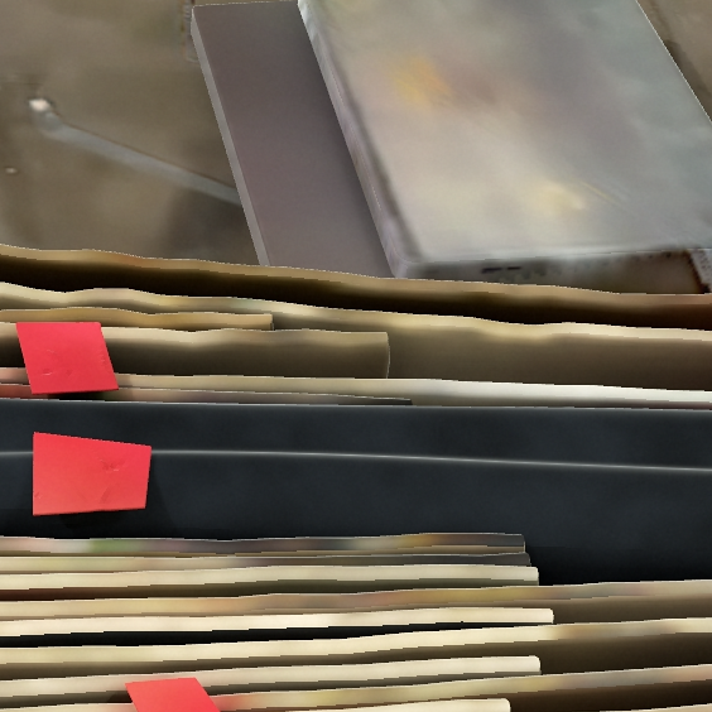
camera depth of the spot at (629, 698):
13.0 inches
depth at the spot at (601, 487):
14.2 inches
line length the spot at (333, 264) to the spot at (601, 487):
4.8 inches
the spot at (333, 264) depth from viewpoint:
18.4 inches
